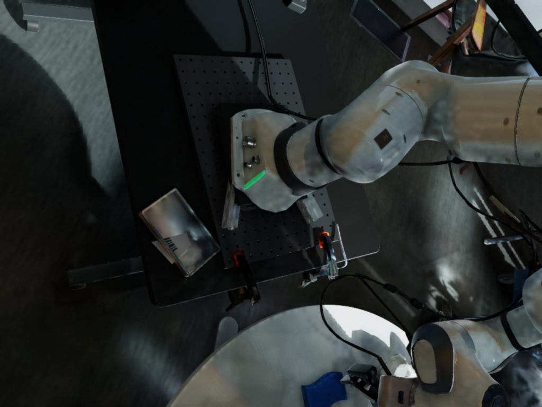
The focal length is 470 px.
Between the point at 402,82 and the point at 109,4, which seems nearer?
the point at 402,82

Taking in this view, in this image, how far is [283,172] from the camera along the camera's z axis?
0.854m

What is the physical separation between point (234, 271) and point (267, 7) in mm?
668

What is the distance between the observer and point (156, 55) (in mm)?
973

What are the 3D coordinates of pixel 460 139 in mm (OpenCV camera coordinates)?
(242, -81, 602)

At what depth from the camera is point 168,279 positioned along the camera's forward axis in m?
0.871

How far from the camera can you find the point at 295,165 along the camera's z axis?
0.830 metres

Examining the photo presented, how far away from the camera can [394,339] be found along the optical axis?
122.5cm

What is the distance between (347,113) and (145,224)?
17.07 inches

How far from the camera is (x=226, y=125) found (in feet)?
3.149

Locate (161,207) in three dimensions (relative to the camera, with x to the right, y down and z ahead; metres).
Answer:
(-0.207, 0.008, 0.894)

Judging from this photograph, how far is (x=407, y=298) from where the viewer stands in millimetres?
841

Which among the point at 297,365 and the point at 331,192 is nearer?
the point at 297,365

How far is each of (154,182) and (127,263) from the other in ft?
2.363

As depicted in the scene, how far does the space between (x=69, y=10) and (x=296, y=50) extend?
0.926m

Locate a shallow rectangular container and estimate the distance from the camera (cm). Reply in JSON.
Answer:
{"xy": [182, 245], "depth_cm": 89.6}

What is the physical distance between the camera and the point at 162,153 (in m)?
0.926
